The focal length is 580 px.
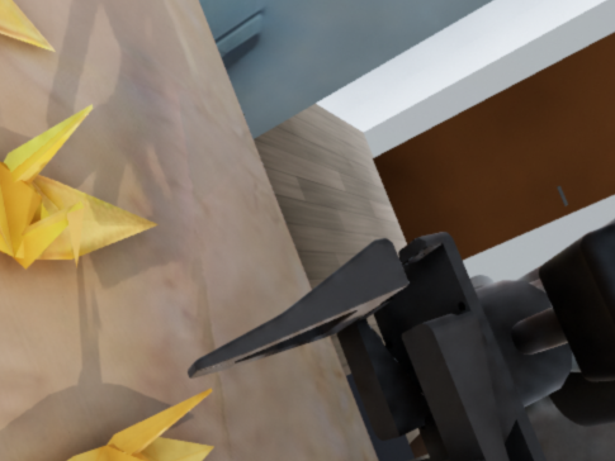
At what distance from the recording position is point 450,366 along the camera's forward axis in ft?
0.634

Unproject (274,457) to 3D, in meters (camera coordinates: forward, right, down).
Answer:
(0.308, -0.017, 0.126)

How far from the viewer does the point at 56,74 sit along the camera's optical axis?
1.013ft

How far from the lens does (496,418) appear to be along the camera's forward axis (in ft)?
0.640

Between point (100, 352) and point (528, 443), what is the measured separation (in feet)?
0.572

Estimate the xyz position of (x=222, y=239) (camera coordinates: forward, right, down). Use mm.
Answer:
(365, -49, 8)

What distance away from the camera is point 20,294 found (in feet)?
0.756

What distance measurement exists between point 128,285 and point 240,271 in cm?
9.6

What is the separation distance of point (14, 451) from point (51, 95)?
0.169 metres

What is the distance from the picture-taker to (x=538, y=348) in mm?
204

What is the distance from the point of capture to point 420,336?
203mm

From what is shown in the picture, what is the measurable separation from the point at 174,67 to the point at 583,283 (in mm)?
329

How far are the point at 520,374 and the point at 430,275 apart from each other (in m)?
0.053

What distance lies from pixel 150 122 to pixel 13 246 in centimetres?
15.1

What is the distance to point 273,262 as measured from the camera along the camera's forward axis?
1.335 feet

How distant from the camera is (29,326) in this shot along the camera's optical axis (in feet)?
0.743

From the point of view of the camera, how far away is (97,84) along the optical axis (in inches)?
13.09

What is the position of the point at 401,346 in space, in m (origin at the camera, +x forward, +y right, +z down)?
(0.252, 0.043, 0.053)
